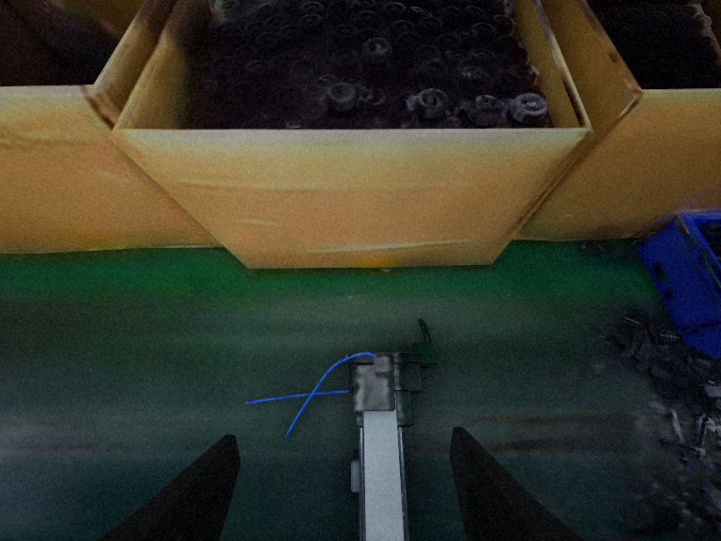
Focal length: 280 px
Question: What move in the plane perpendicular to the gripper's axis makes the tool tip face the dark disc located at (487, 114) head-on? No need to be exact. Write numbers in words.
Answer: nine centimetres right, twelve centimetres up

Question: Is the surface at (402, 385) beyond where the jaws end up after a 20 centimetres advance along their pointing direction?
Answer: nope

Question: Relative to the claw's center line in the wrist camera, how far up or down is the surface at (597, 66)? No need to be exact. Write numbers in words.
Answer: sixteen centimetres up

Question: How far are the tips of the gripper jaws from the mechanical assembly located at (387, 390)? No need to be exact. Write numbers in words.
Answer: thirteen centimetres

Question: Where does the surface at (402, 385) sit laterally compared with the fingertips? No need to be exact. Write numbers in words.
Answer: four centimetres right

